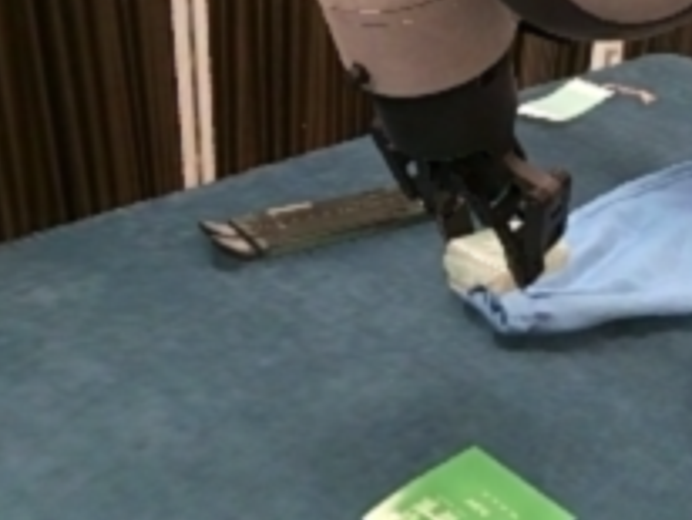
As seen in the photo, which lies farther from the camera: the green packet at (458, 518) or the folded stand at (304, 233)? Tell me briefly.

The folded stand is further away.

Which would the camera see as farther away: the spot at pixel (401, 72) or the spot at pixel (613, 387)? Tell me briefly.

That's the spot at pixel (613, 387).

How much is the distance from the green packet at (458, 518) to the spot at pixel (401, 72)? Tell me briefly.

I get 25.8 cm.

Depth estimate for the spot at pixel (183, 323), please. Tell me briefly.

It's about 65.7 cm away.

Is it the spot at pixel (136, 263) or the spot at pixel (206, 478) that's closer to the camera? Tell me briefly.

the spot at pixel (206, 478)

Checking: how far is the spot at pixel (132, 333) from my camera right now? Tell me briefly.

About 64.4 cm.

distance the folded stand at (304, 233) and the spot at pixel (230, 276)
Tell me briefly.

Approximately 8.1 cm.

